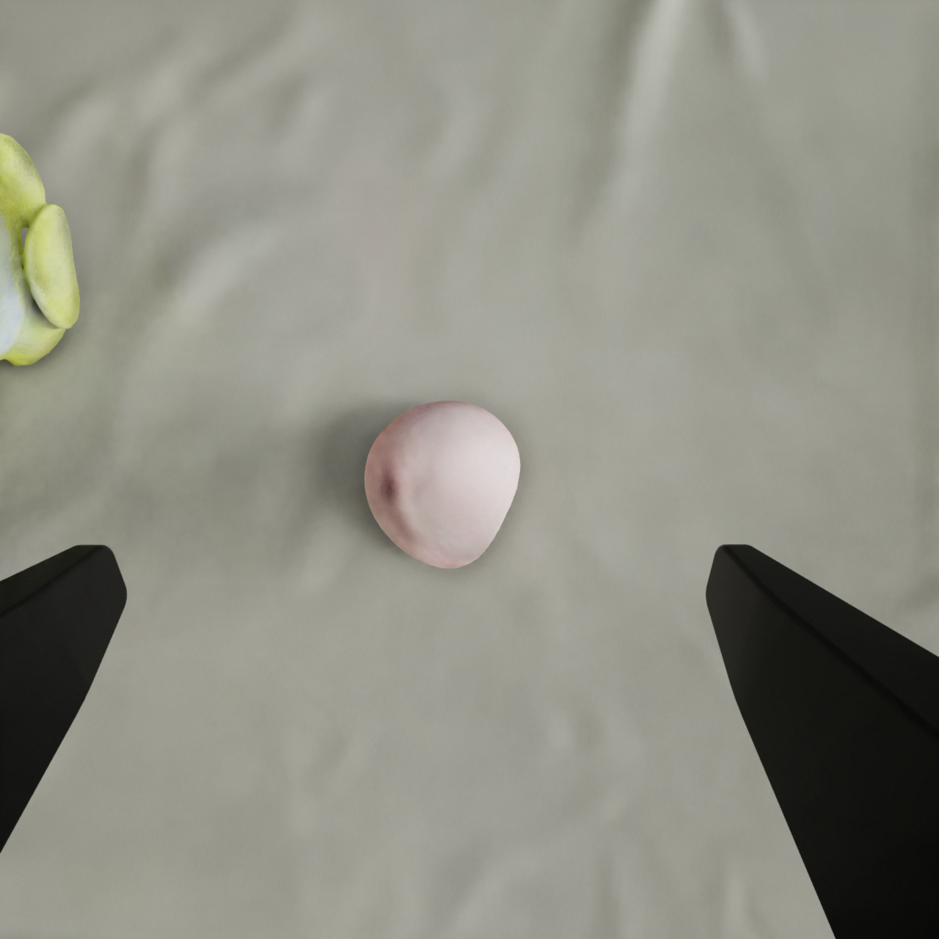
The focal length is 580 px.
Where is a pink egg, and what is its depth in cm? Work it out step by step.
Location: (461, 451)
Edge pixels: (404, 550), (476, 405)
Apparent size = sqrt((476 - 404)^2 + (550 - 405)^2) = 162 px
Real size ≈ 6.5 cm
Distance = focal length * real size / apparent size = 580 * 6.5 / 162 = 23.3 cm
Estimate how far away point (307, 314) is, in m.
0.286
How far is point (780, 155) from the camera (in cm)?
30.3
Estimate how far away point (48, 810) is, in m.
0.245
